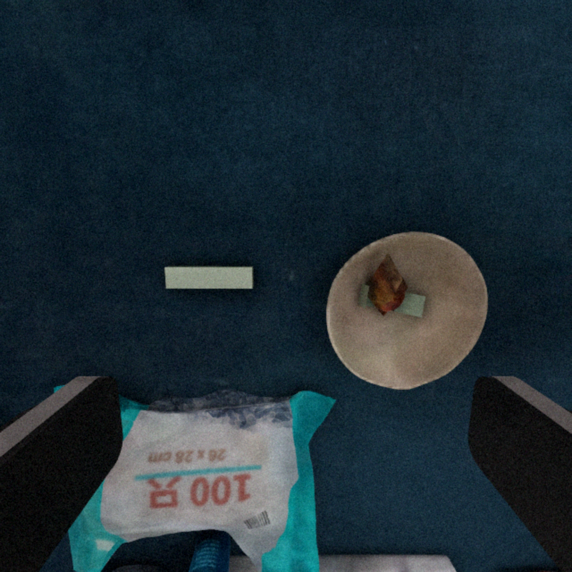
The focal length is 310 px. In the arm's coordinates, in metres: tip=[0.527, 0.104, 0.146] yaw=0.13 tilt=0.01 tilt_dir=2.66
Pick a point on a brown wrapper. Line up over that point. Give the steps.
Brown wrapper: at (389, 290)
Spot straight below the gripper: (289, 275)
Offset right in the image ≈ 0.081 m
Offset up in the image ≈ -0.008 m
Image right, in the arm's axes = (cos(yaw), sin(yaw)) = (cos(0.13), sin(0.13)) = (0.992, 0.130)
Image up, in the arm's axes = (-sin(yaw), cos(yaw)) = (-0.130, 0.992)
Move = offset right × image right + offset up × image up = 0.081 × (0.992, 0.130) + (-0.008) × (-0.130, 0.992) = (0.081, 0.003) m
Goal = tip + move = (0.527, 0.104) + (0.081, 0.003) = (0.608, 0.107) m
Length of the move = √(0.081² + 0.003²) = 0.081 m
Lined up before moving (within 0.02 m)? 0.081 ≥ 0.02, so no
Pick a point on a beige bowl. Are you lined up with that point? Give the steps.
Beige bowl: at (417, 342)
Spot straight below the gripper: (289, 275)
Offset right in the image ≈ 0.108 m
Offset up in the image ≈ -0.053 m
Image right, in the arm's axes = (cos(yaw), sin(yaw)) = (cos(0.13), sin(0.13)) = (0.992, 0.130)
Image up, in the arm's axes = (-sin(yaw), cos(yaw)) = (-0.130, 0.992)
Move = offset right × image right + offset up × image up = 0.108 × (0.992, 0.130) + (-0.053) × (-0.130, 0.992) = (0.114, -0.039) m
Goal = tip + move = (0.527, 0.104) + (0.114, -0.039) = (0.641, 0.065) m
Length of the move = √(0.114² + (-0.039)²) = 0.120 m
Lined up (within 0.02 m)? 0.120 ≥ 0.02, so no
